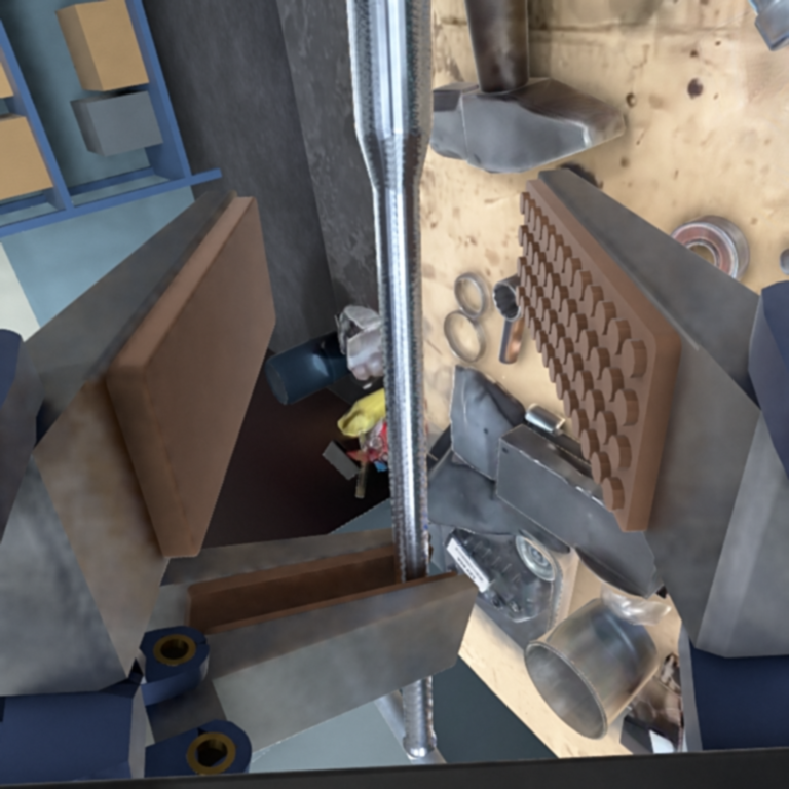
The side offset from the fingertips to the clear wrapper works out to 18.8 cm right.
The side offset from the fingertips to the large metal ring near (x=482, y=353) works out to 7.7 cm right.
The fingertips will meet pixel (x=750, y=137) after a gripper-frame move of 16.6 cm right, 2.0 cm down and 21.4 cm forward.
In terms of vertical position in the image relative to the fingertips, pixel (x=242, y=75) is further up.
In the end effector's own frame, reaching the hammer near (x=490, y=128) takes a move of 6.0 cm right, 3.0 cm down and 29.9 cm forward.
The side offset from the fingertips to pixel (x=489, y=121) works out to 5.9 cm right.
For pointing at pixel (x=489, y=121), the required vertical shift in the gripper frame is down.
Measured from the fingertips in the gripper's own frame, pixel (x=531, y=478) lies 10.0 cm right, 25.1 cm down and 25.9 cm forward.
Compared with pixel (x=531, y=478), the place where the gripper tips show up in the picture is higher.
